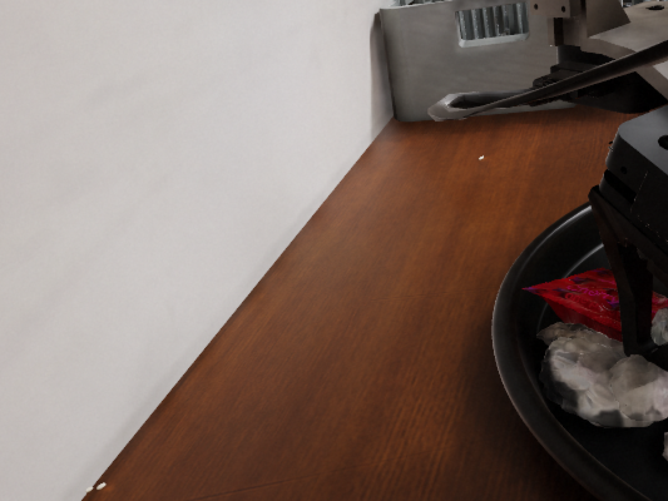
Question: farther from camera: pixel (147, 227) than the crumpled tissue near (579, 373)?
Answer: Yep.

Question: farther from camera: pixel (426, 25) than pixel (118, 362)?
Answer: Yep.

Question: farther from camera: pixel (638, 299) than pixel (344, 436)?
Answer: Nope.

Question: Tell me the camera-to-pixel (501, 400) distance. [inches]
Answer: 13.5

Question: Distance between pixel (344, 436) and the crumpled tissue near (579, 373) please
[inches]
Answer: 3.9

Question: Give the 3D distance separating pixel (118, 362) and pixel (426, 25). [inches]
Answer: 18.2

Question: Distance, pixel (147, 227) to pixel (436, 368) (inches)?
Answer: 6.0

